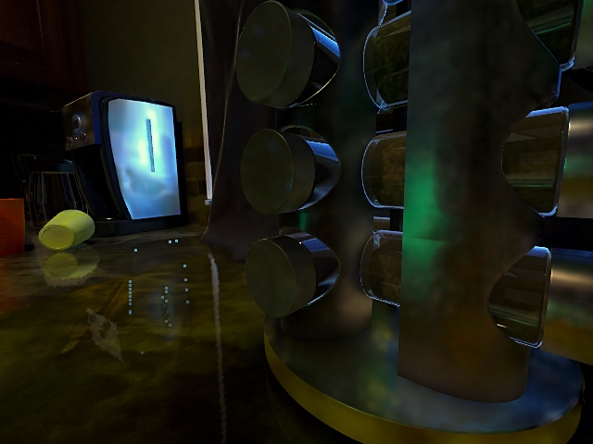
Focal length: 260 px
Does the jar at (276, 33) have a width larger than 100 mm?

No

